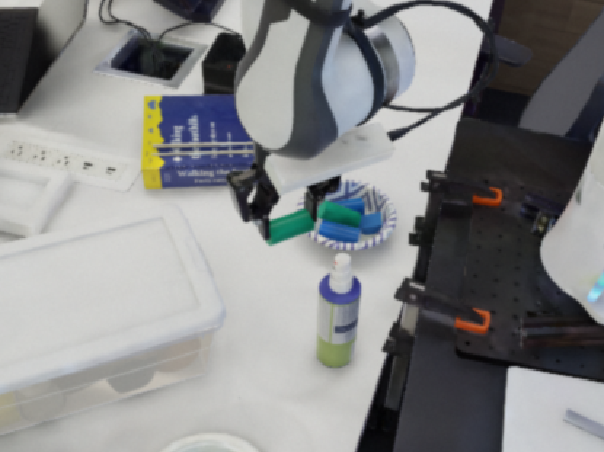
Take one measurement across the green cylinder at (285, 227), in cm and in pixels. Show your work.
Physical span ≈ 5.6 cm
Opposite edges: (269, 233), (311, 219)
Span in pixels = √((311 - 269)² + (233 - 219)²) = 44 px
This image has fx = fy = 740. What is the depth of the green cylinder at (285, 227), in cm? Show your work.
Depth = focal length · physical span / span in pixels = 740 · 5.6 / 44 = 94.2 cm
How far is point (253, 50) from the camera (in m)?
0.587
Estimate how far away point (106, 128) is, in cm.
123.5
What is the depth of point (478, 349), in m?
0.807
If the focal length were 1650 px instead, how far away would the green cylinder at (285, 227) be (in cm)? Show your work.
Depth = focal length · physical span / span in pixels = 1650 · 5.6 / 44 = 210.0 cm
